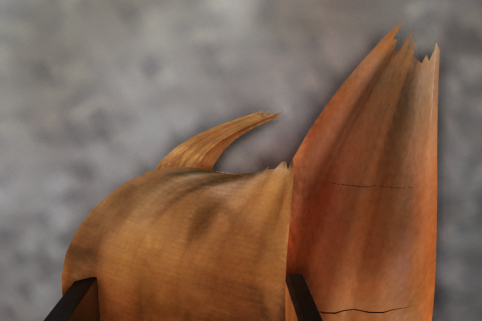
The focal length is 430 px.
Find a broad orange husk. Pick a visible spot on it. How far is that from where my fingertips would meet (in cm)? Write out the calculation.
Where the fingertips would meet: at (193, 292), depth ≈ 15.6 cm
Broad orange husk: at (174, 284), depth ≈ 14.6 cm
Forward = object depth − fingertip depth = 14.6 − 15.6 = -1.0 cm
Right of the fingertips ≈ -0.6 cm
Down from the fingertips ≈ -0.6 cm
Distance = √(forward² + right² + down²) = √((-1.0)² + (-0.6)² + (-0.6)²) = 1.3 cm
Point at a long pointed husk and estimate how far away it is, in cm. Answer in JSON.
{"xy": [202, 151], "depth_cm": 17.0}
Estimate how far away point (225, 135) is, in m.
0.168
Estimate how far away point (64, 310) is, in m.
0.125
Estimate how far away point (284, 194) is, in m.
0.134
